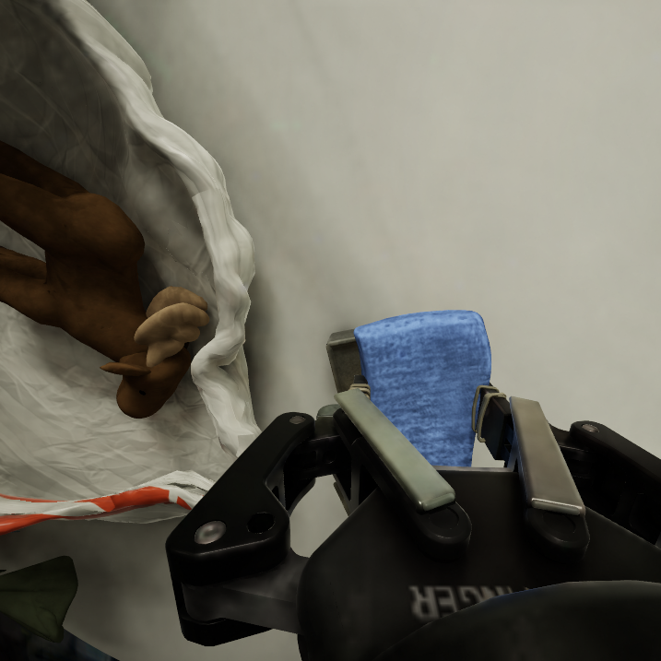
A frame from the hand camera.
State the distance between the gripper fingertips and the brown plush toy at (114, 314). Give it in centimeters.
24.0 cm.
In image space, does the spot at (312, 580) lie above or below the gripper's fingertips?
Below.
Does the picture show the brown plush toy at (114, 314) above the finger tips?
Yes.
